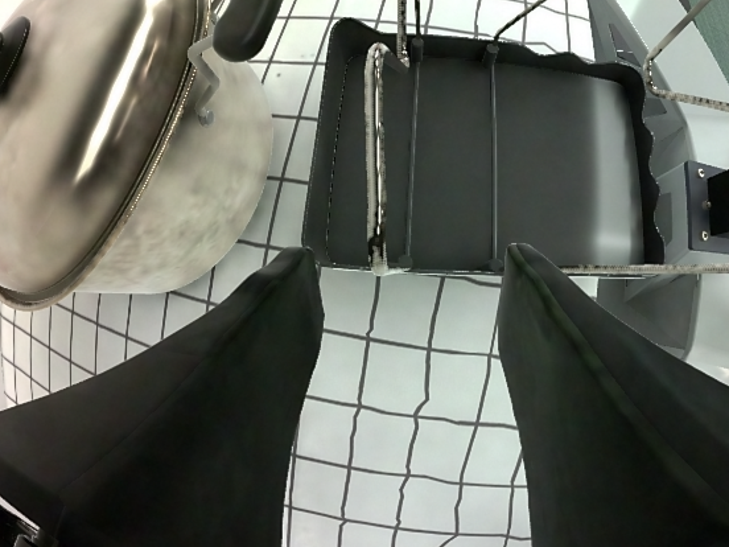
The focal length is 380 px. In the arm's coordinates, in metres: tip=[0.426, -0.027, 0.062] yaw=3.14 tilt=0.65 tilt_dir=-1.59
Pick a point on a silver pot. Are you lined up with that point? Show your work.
Silver pot: at (211, 132)
Going straight down, the gripper lands at: (412, 283)
Gap right in the image ≈ -0.098 m
Gap up in the image ≈ 0.070 m
Image right, in the arm's axes = (cos(yaw), sin(yaw)) = (cos(3.14), sin(3.14)) = (-1.000, 0.002)
Image up, in the arm's axes = (-sin(yaw), cos(yaw)) = (-0.002, -1.000)
Move = gap right × image right + gap up × image up = -0.098 × (-1.000, 0.002) + 0.070 × (-0.002, -1.000) = (0.098, -0.070) m
Goal = tip + move = (0.426, -0.027) + (0.098, -0.070) = (0.524, -0.097) m
Distance to move = √(0.098² + (-0.070)²) = 0.120 m
Lined up (within 0.02 m)? 0.120 ≥ 0.02, so no
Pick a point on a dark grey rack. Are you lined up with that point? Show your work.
Dark grey rack: at (519, 167)
Going straight down, the gripper lands at: (412, 283)
Gap right in the image ≈ 0.062 m
Gap up in the image ≈ 0.065 m
Image right, in the arm's axes = (cos(yaw), sin(yaw)) = (cos(3.14), sin(3.14)) = (-1.000, 0.002)
Image up, in the arm's axes = (-sin(yaw), cos(yaw)) = (-0.002, -1.000)
Move = gap right × image right + gap up × image up = 0.062 × (-1.000, 0.002) + 0.065 × (-0.002, -1.000) = (-0.062, -0.065) m
Goal = tip + move = (0.426, -0.027) + (-0.062, -0.065) = (0.364, -0.092) m
Distance to move = √((-0.062)² + (-0.065)²) = 0.090 m
Lined up (within 0.02 m)? 0.090 ≥ 0.02, so no
